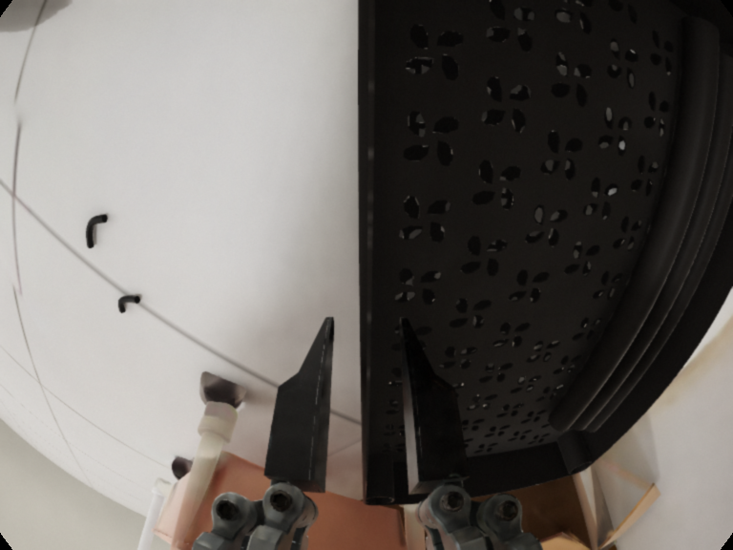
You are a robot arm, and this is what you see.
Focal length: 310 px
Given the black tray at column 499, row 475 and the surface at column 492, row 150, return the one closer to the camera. surface at column 492, row 150
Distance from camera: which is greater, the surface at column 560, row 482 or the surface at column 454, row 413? surface at column 560, row 482
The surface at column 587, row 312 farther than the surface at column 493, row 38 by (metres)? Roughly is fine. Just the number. 0.03
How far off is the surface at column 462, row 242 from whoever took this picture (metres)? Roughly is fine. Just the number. 0.11
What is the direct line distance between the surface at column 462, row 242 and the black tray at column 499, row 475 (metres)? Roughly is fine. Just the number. 0.21
